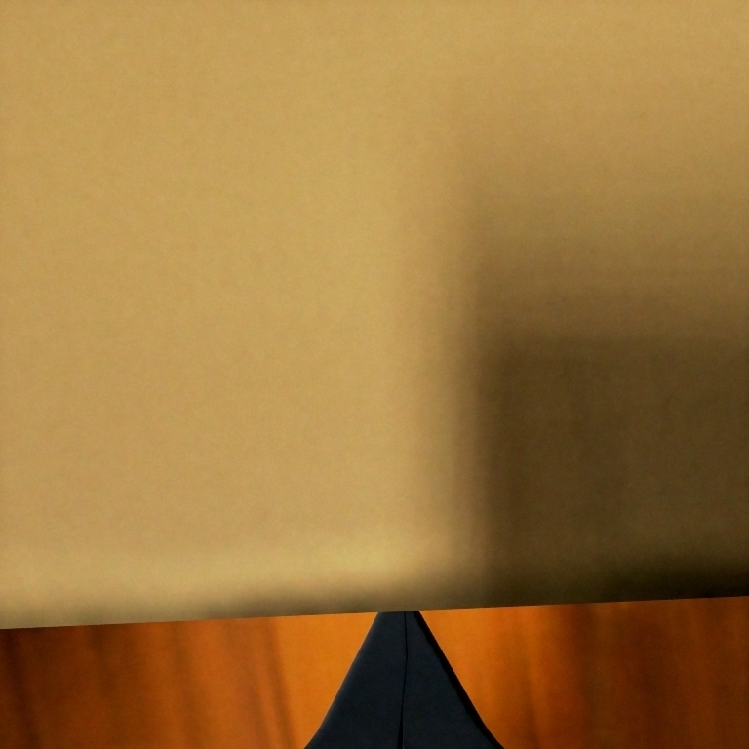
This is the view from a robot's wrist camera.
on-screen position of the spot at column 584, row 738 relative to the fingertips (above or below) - below
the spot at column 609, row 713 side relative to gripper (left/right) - right
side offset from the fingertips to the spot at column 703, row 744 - right: 8.7 centimeters
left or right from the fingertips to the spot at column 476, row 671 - right
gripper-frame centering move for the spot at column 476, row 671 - right: 2.3 centimeters, down: 9.1 centimeters
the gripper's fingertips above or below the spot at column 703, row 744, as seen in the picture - above
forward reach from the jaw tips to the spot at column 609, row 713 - 8.9 centimeters
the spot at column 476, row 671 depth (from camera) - 23.3 centimeters
